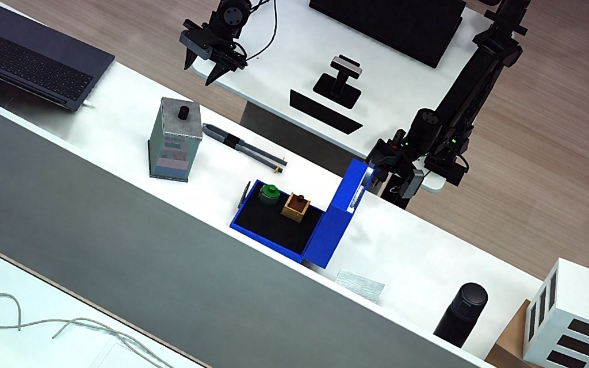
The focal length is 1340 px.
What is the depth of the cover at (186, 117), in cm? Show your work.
True size ≈ 8.4 cm
Opposite edges: (163, 114), (201, 120)
Apparent size = √((201 - 163)² + (120 - 114)²) = 38 px
Depth = focal length · true size / apparent size = 1340 · 8.4 / 38 = 296.2 cm
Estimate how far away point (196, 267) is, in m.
2.427
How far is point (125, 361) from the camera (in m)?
2.524
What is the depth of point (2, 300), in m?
2.543
